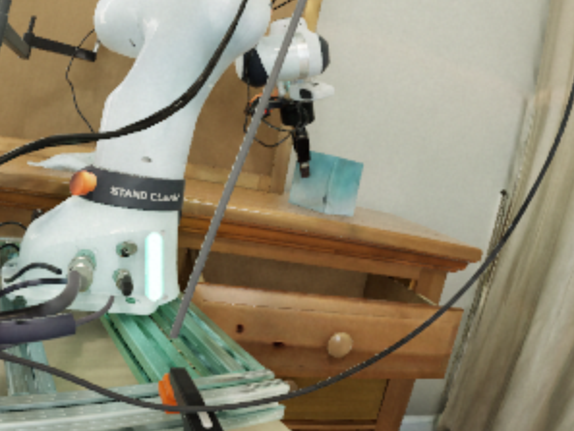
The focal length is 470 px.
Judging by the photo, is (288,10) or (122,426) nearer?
(122,426)

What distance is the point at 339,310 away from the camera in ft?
2.589

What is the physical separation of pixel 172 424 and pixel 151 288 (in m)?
0.181

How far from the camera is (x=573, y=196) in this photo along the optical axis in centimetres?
122.8

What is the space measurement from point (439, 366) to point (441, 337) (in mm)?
65

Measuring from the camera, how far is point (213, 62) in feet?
1.343

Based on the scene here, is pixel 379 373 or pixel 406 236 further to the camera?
pixel 406 236

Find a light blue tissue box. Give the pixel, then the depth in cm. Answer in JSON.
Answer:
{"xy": [331, 198], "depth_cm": 102.8}

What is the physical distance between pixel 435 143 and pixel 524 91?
1.491 ft

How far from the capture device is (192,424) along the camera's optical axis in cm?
26.0

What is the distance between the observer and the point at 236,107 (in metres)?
1.242

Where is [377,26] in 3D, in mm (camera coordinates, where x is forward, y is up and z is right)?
(1400, 609, 278)

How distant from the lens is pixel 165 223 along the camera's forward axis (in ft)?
1.700

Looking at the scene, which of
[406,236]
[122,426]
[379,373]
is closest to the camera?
[122,426]

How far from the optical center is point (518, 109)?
1.578 meters

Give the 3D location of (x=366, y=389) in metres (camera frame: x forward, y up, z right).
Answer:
(1.075, -0.422, 0.191)

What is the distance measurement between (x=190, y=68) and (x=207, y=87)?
42mm

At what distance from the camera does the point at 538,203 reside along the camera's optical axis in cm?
142.0
